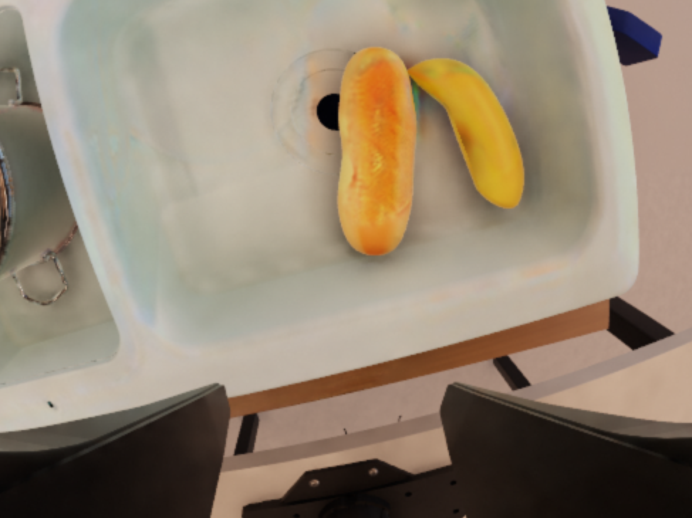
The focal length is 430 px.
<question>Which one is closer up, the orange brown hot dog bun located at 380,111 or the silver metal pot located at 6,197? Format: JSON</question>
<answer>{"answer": "silver metal pot"}</answer>
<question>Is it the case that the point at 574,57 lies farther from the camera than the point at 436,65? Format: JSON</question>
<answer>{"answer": false}</answer>
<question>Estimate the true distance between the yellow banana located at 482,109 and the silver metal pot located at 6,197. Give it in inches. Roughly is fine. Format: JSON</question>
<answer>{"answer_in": 8}</answer>
